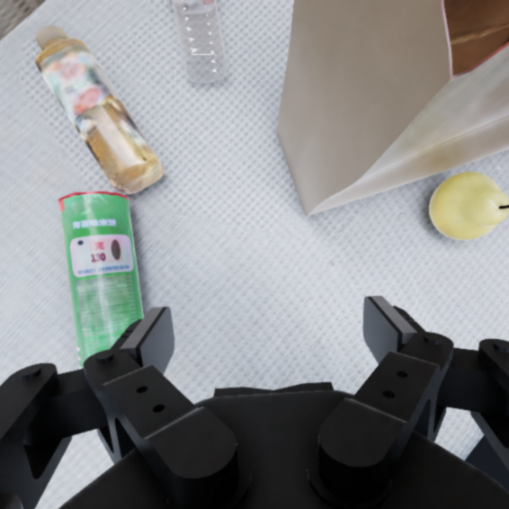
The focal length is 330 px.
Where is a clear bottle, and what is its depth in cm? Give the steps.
Pixel: (200, 31)
Endpoints: (179, 43), (222, 35)
Size in pixels = √((222 − 179)² + (43 − 35)²) = 44 px
Physical size ≈ 4.6 cm
Distance = focal length × physical size ÷ size in pixels = 330 × 4.6 ÷ 44 = 34.5 cm
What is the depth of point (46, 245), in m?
0.37
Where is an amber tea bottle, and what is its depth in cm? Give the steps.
Pixel: (70, 75)
Endpoints: (75, 128), (121, 99)
Size in pixels = √((121 − 75)² + (128 − 99)²) = 54 px
Physical size ≈ 5.3 cm
Distance = focal length × physical size ÷ size in pixels = 330 × 5.3 ÷ 54 = 32.4 cm
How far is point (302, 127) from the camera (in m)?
0.31
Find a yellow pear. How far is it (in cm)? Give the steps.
Pixel: (477, 207)
Endpoints: (452, 176), (491, 230)
Size in pixels = √((491 − 452)² + (230 − 176)²) = 67 px
Physical size ≈ 7.1 cm
Distance = focal length × physical size ÷ size in pixels = 330 × 7.1 ÷ 67 = 35.0 cm
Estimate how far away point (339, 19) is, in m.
0.20
